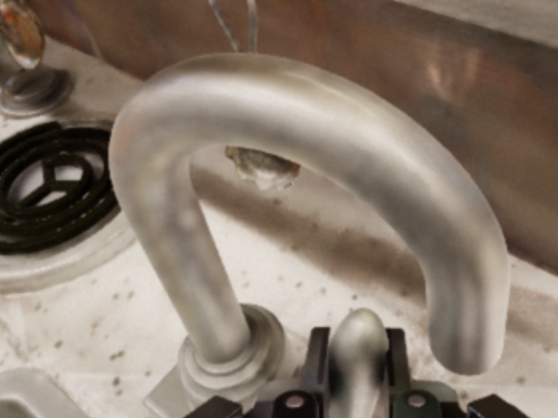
> To grab the hanging utensil seen at (24, 47), do I steer left or right?
(1) left
(2) right
(1) left
> how much left or right till im lined up with the hob knob
(1) 0.231 m left
(2) 0.231 m right
(1) 0.231 m left
> Suppose you drive the end effector forward by 0.08 m. Would you still come up short of the hanging utensil seen at (24, 47)?
(1) Yes
(2) No
(1) Yes
